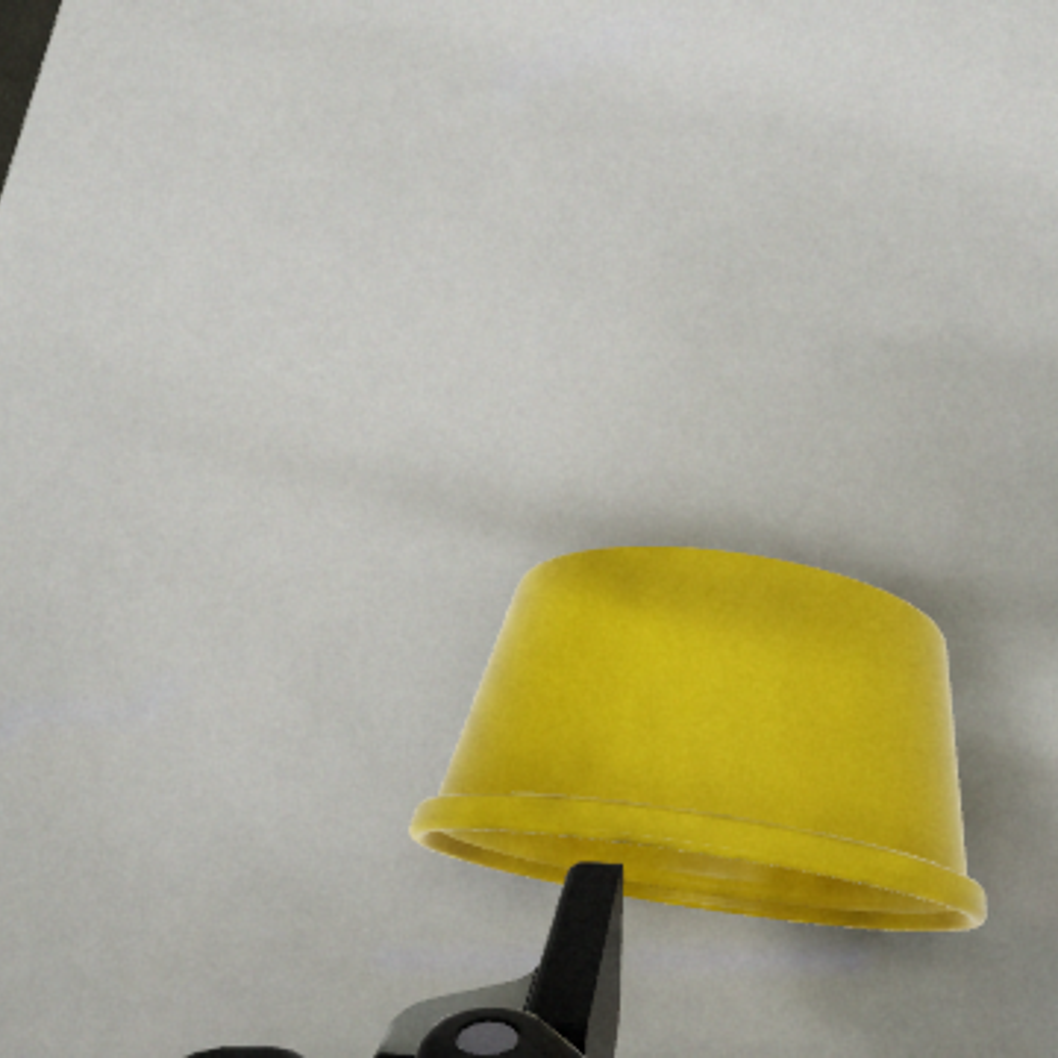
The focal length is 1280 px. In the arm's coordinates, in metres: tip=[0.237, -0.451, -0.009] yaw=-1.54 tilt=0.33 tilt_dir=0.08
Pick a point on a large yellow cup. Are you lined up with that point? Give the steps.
Large yellow cup: pixel (598, 709)
Spot straight below the gripper: (957, 892)
Offset right in the image ≈ -0.049 m
Offset up in the image ≈ 0.023 m
Image right, in the arm's axes = (cos(yaw), sin(yaw)) = (cos(-1.54), sin(-1.54)) = (0.031, -1.000)
Image up, in the arm's axes = (-sin(yaw), cos(yaw)) = (1.000, 0.031)
Move = offset right × image right + offset up × image up = -0.049 × (0.031, -1.000) + 0.023 × (1.000, 0.031) = (0.021, 0.050) m
Target = tip + move = (0.237, -0.451) + (0.021, 0.050) = (0.258, -0.401) m
Length of the move = √(0.021² + 0.050²) = 0.054 m
Lined up (within 0.02 m)? 0.054 ≥ 0.02, so no
